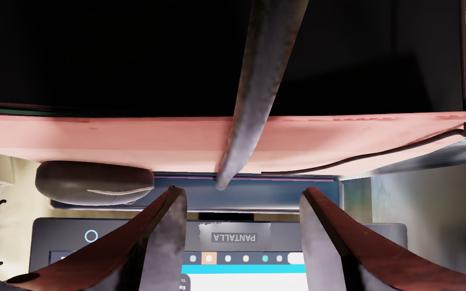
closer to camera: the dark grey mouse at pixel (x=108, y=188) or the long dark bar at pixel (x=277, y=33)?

long dark bar

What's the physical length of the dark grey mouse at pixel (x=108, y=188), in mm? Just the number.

91

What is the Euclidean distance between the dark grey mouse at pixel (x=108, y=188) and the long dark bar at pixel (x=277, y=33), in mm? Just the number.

263

